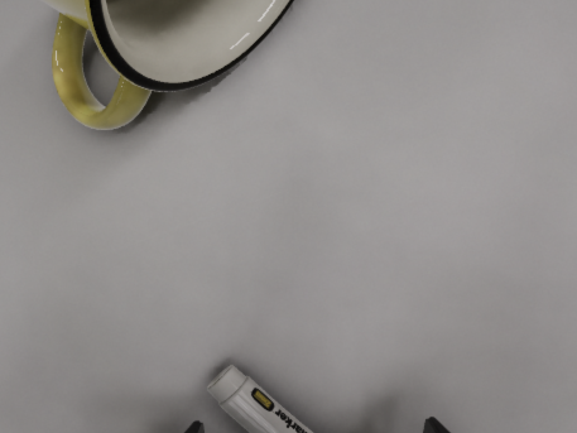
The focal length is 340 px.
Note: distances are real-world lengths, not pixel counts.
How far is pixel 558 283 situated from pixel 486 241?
4.6 cm

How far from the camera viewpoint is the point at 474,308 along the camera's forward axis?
0.378 ft

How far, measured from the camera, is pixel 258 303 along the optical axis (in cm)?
11.6

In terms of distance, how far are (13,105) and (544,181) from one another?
254 mm

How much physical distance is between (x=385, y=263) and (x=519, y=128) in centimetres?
8.7

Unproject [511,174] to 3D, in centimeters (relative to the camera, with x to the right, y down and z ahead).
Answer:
(9.3, -1.7, 12.1)

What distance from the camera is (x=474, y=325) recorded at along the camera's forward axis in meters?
0.114

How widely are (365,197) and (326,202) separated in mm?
14

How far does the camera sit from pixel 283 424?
98mm

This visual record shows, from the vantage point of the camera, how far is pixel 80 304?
0.115 m

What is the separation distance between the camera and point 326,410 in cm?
11.1

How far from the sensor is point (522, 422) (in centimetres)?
10.9

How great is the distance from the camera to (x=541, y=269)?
4.58 inches

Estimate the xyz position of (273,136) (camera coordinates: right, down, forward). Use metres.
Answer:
(-0.006, -0.029, 0.122)

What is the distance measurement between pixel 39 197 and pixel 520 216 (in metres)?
0.203

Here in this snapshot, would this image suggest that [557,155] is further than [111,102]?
Yes

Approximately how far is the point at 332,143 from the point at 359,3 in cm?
7.0

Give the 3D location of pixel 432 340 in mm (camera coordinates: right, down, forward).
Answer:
(53, 47, 114)

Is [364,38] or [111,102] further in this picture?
[364,38]

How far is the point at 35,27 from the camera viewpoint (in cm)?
12.9
